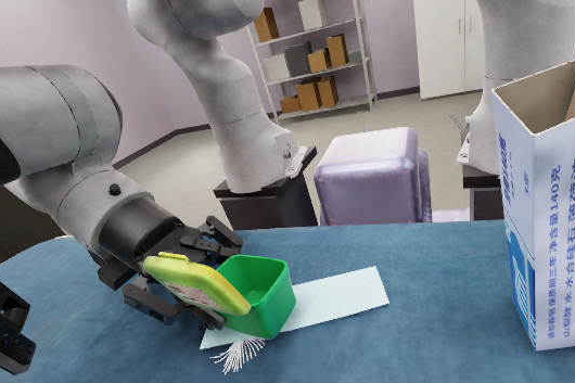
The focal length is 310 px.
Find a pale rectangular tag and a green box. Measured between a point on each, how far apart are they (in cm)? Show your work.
Pale rectangular tag: pixel (355, 289), depth ≈ 36.7 cm
Green box: pixel (252, 291), depth ≈ 39.7 cm
Difference in the image plane ≈ 12.9 cm
Depth difference = 39.7 - 36.7 = 3.0 cm
Distance = √(difference in the image plane² + depth difference²) = √(12.9² + 3.0²) = 13.2 cm
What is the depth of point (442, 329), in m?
0.300
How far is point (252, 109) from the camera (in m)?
0.587
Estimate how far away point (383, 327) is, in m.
0.317
